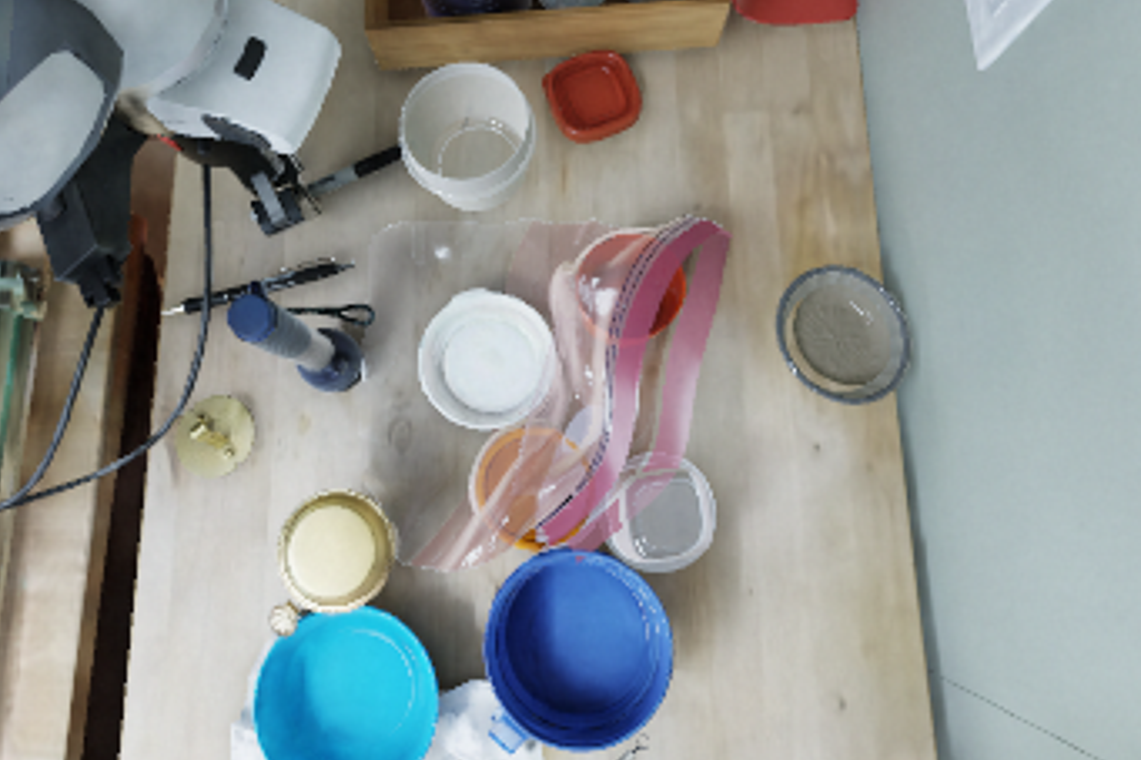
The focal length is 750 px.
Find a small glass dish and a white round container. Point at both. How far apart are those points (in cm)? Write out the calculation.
Small glass dish: at (861, 353), depth ≈ 52.0 cm
White round container: at (510, 346), depth ≈ 54.1 cm
Difference in the image plane ≈ 24.3 cm
Depth difference = 54.1 - 52.0 = 2.1 cm
Distance = sqrt(difference in the image plane^2 + depth difference^2) = sqrt(24.3^2 + 2.1^2) = 24.4 cm
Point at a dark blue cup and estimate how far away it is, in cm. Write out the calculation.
Location: (567, 647)
Opposite edges: (485, 655), (671, 647)
Apparent size = sqrt((671 - 485)^2 + (655 - 647)^2) = 186 px
Actual size ≈ 10.9 cm
Depth = focal length * actual size / apparent size = 750 * 10.9 / 186 = 44.0 cm
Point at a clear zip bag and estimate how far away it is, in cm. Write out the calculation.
Location: (413, 276)
Opposite edges: (361, 397), (695, 390)
Apparent size = sqrt((695 - 361)^2 + (397 - 390)^2) = 334 px
Actual size ≈ 23.4 cm
Depth = focal length * actual size / apparent size = 750 * 23.4 / 334 = 52.5 cm
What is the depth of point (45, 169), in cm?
29.4
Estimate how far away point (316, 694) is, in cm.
49.9
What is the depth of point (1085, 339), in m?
0.34
